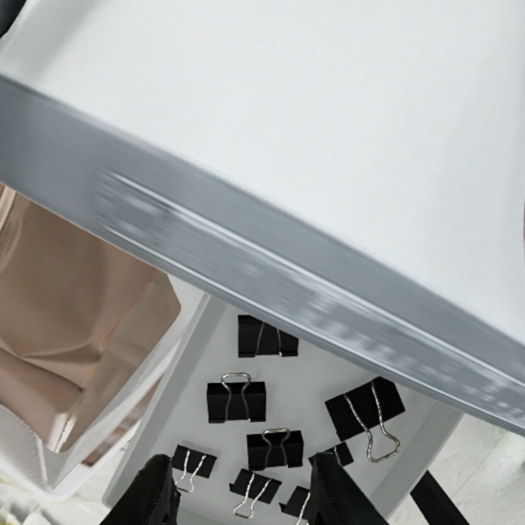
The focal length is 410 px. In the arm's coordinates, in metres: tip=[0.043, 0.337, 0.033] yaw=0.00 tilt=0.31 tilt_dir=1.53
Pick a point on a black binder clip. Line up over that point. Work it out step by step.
Black binder clip: at (239, 403)
Spot straight below the gripper: (238, 374)
Error right in the picture ~ 0.000 m
Error up in the picture ~ -0.016 m
Picture right, in the arm's axes = (cos(yaw), sin(yaw)) = (cos(0.00), sin(0.00)) = (1.000, 0.000)
Picture up, in the arm's axes = (-sin(yaw), cos(yaw)) = (0.000, 1.000)
Move = error right * picture right + error up * picture up = 0.000 * (1.000, 0.000) + (-0.016) * (0.000, 1.000) = (0.000, -0.016) m
Target = tip + move = (0.043, 0.337) + (0.000, -0.016) = (0.043, 0.321) m
Distance to move = sqrt(0.000**2 + (-0.016)**2) = 0.016 m
Lined up to begin with (within 0.02 m)? 0.016 < 0.02, so yes
